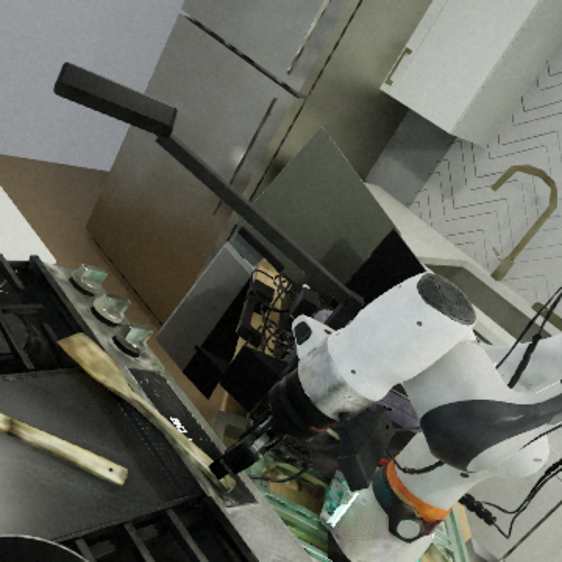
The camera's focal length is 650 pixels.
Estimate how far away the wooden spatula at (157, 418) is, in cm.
86.0
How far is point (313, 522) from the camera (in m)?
1.124
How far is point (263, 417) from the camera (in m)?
0.759
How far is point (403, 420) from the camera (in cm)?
116.8
